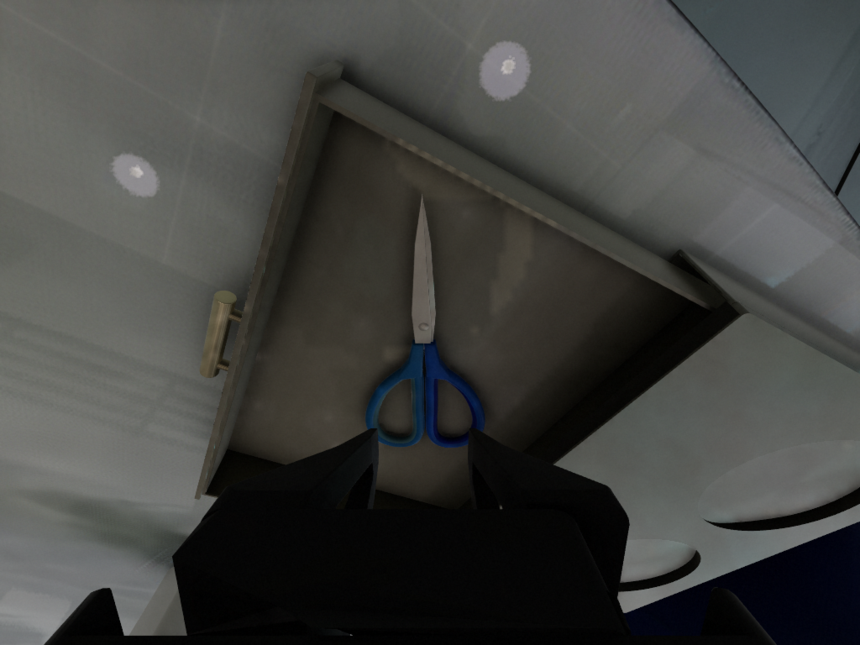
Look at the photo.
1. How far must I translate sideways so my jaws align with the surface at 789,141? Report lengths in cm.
12.9cm to the right
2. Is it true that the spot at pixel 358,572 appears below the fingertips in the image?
Yes
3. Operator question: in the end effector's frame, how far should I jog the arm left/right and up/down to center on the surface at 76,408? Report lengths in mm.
209mm to the left, then 26mm down
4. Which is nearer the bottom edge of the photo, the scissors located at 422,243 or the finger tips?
The finger tips
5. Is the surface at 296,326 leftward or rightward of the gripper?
Left
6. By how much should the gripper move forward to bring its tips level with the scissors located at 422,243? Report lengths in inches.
0.9in
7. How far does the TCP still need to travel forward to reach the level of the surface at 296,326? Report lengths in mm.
45mm
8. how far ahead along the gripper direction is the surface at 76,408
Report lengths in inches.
3.0in
